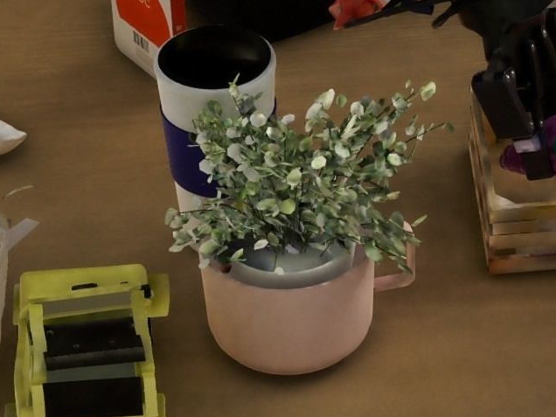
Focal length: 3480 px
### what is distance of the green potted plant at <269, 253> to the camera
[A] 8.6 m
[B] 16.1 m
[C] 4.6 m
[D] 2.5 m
[D]

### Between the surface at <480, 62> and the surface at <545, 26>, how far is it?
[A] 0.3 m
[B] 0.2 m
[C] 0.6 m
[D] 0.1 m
[B]

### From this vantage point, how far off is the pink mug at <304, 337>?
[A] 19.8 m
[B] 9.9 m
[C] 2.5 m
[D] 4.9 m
[C]

